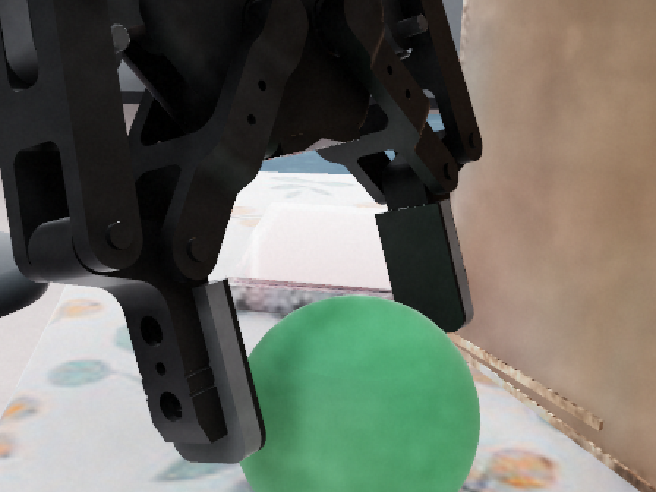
Given the spot at pixel (x=338, y=160) and the spot at pixel (x=57, y=378), return the one closer to the camera.
A: the spot at pixel (x=338, y=160)
B: the spot at pixel (x=57, y=378)
Answer: A
Would you say the spot at pixel (x=400, y=169) or the spot at pixel (x=400, y=399) is farther from the camera?
A: the spot at pixel (x=400, y=399)
B: the spot at pixel (x=400, y=169)
Answer: B
How far away does the spot at pixel (x=639, y=450) sit from the point where this was shot?
A: 89 millimetres
B: 439 millimetres
C: 151 millimetres
D: 258 millimetres
Answer: D
Any idea how far the spot at pixel (x=639, y=450) is from the spot at pixel (x=246, y=444)?
A: 1367 millimetres
B: 286 millimetres
C: 625 millimetres
D: 131 millimetres
Answer: D
